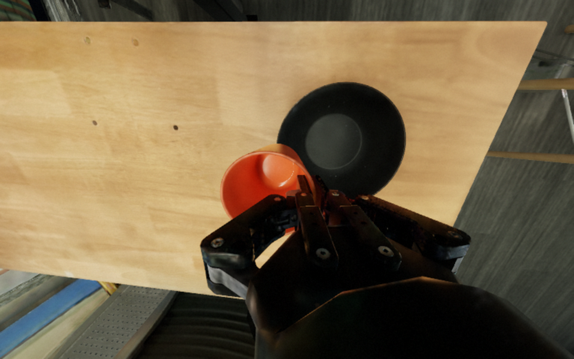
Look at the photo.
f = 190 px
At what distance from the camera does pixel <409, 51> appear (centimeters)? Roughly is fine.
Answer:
26 cm
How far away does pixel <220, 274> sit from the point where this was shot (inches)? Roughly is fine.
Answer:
3 in
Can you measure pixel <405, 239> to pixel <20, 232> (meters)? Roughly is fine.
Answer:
0.87 m
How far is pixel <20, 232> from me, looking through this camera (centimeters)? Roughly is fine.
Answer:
49 cm
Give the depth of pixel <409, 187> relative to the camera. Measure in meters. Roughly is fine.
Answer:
0.33 m
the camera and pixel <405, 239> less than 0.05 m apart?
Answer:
nope
